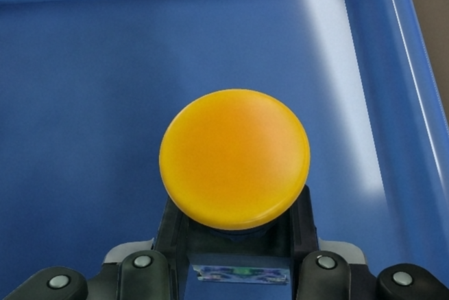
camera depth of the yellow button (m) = 0.136
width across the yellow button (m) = 0.033
